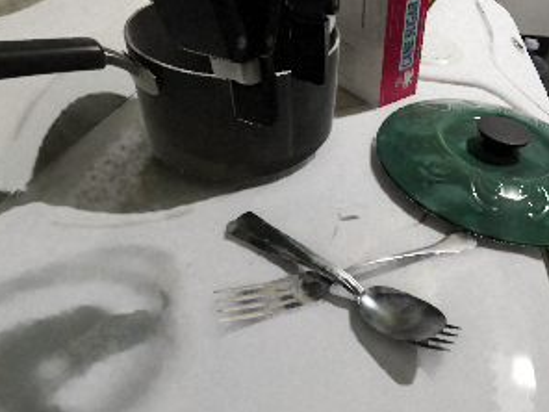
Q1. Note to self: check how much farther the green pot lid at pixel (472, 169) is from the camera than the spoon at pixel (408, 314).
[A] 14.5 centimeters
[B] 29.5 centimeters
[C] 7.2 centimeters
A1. [C] 7.2 centimeters

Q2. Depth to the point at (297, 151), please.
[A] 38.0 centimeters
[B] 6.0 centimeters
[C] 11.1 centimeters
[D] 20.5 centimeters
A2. [A] 38.0 centimeters

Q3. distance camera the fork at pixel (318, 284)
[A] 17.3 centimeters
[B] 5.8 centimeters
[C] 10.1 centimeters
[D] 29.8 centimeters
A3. [D] 29.8 centimeters

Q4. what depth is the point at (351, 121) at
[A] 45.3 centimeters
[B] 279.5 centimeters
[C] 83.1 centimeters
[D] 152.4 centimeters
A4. [A] 45.3 centimeters

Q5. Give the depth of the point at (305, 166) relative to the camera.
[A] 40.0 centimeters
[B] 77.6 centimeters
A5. [A] 40.0 centimeters

